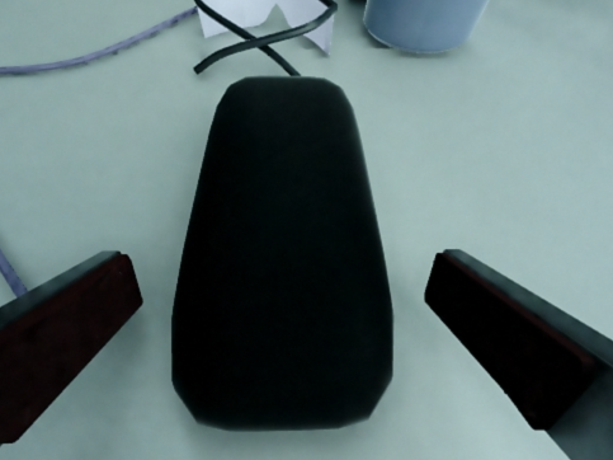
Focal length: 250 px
**Question:** how much do we translate the arm in the plane perpendicular to the gripper's axis to target the safety glasses at (221, 9)
Round it.
**Answer:** 4 centimeters to the left; 11 centimeters up

**Question:** Please say if the point at (331, 136) is on the left or right of the tool.
**Answer:** Right

**Question:** Where is the point at (409, 149) left-right relative to the gripper fingers, and how far? Round it.
**Answer:** 6 centimeters to the right

**Question:** Forward distance along the gripper's pointing direction, fingertips to the safety glasses at (221, 9)? Round it.
**Answer:** About 15 centimeters

